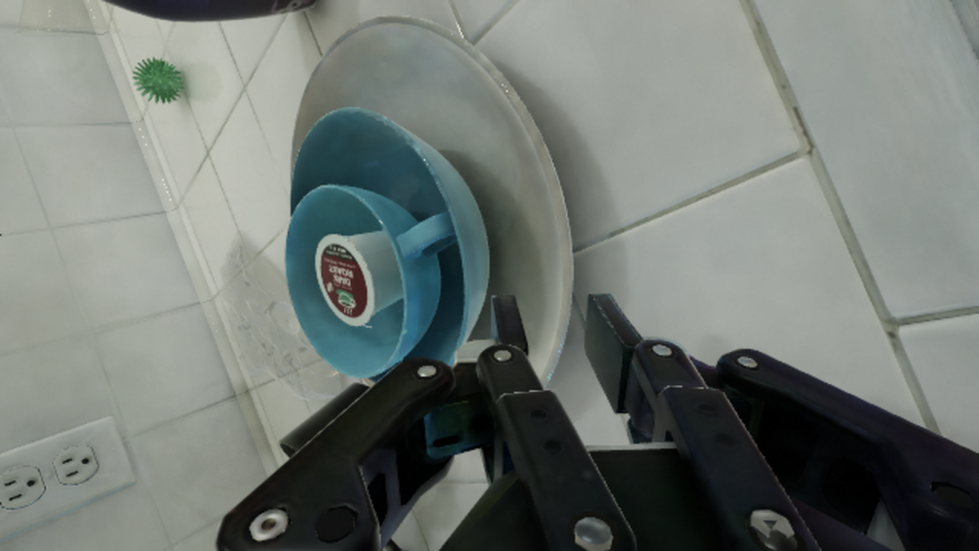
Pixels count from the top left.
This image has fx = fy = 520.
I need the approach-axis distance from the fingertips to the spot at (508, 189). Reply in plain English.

Approximately 3.6 inches.

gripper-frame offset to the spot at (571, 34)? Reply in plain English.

The hand-frame displacement from the fingertips to the spot at (571, 34) is 0.8 inches to the right, 3.6 inches up and 3.1 inches forward.

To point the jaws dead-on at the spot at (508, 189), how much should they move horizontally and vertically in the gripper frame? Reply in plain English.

Go 0.1 inches to the left and 1.0 inches up.

